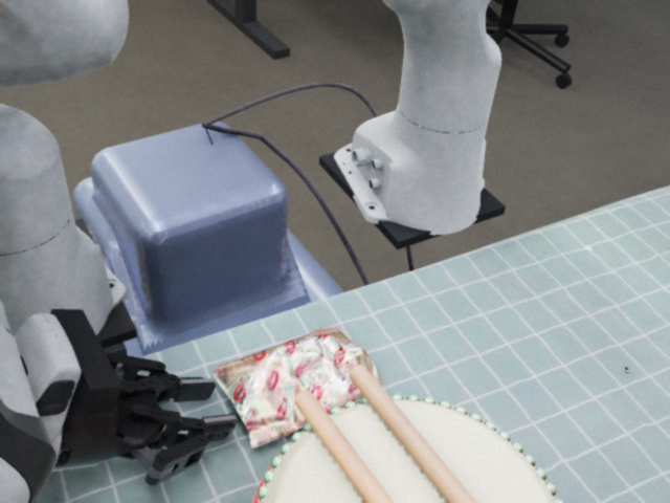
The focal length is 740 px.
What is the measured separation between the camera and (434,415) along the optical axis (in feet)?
1.83

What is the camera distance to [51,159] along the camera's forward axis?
63.7 cm

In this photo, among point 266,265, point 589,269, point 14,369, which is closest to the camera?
point 14,369

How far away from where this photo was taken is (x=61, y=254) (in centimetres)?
68.5

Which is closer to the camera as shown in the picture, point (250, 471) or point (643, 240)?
point (250, 471)

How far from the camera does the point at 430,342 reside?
0.80 m

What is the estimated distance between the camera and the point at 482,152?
92.0 cm

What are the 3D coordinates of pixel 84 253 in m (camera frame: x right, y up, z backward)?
(-0.247, -0.002, -0.726)

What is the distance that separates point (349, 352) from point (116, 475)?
243mm

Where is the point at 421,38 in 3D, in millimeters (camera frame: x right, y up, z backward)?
(90, 223, -771)

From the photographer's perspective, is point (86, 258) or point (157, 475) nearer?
point (157, 475)

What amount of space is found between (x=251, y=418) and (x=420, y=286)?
283 mm

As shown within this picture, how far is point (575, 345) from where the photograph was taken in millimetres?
812

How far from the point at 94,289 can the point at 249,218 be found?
0.798 ft

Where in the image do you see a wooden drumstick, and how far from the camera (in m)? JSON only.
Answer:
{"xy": [436, 477], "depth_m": 0.507}

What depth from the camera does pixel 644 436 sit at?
725 mm

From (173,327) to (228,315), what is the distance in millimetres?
79

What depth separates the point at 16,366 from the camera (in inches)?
17.51
